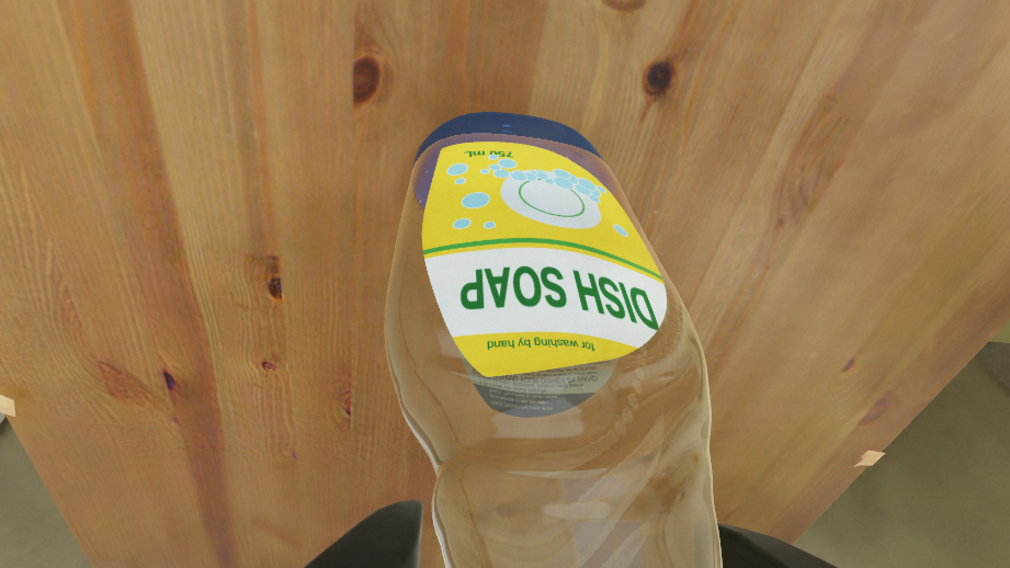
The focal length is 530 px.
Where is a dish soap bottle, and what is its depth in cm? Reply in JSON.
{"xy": [577, 445], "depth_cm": 11.4}
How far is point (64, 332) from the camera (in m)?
0.37
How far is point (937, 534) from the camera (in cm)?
75.5
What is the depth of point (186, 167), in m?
0.30
